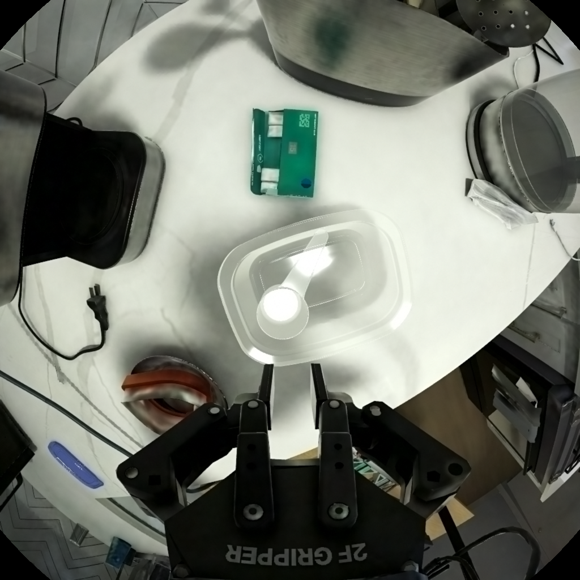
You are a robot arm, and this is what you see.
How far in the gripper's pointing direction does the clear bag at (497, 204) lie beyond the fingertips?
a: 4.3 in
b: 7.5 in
a
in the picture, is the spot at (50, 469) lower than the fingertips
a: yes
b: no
a
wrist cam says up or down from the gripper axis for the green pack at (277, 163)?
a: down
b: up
b
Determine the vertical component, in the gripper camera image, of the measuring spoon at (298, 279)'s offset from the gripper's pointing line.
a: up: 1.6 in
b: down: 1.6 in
a
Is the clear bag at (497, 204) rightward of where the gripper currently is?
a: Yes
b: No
a
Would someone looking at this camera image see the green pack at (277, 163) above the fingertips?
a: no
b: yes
b
